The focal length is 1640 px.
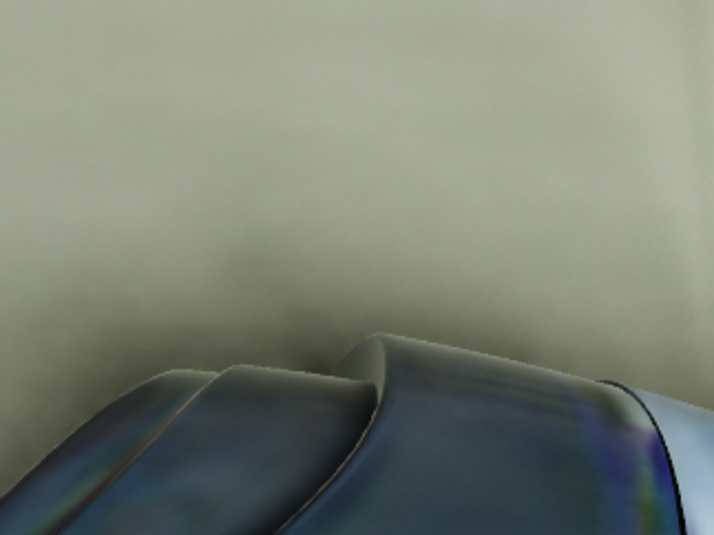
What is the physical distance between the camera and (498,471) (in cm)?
8.7

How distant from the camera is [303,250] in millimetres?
139

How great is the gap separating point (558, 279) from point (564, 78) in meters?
0.018

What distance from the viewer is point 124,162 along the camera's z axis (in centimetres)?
13.8

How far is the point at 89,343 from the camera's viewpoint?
13.5 cm

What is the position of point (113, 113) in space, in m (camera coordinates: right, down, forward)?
(-0.021, -0.013, 0.139)

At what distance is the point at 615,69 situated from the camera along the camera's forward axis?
14.5 cm

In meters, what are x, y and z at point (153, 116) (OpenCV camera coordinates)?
(-0.017, -0.013, 0.139)

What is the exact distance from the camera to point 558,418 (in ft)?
0.300

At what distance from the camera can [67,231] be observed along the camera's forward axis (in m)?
0.136

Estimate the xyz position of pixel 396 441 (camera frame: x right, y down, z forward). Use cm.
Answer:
(0.2, 0.9, 8.6)

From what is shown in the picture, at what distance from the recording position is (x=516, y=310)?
14.0 cm

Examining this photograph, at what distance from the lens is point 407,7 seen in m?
0.144
